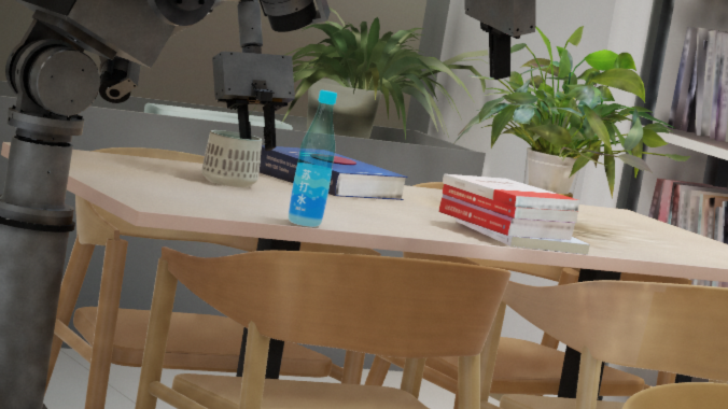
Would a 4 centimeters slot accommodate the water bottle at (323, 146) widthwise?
No.
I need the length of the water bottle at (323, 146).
About 21 centimeters.
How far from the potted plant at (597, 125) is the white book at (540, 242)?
About 28 centimeters.
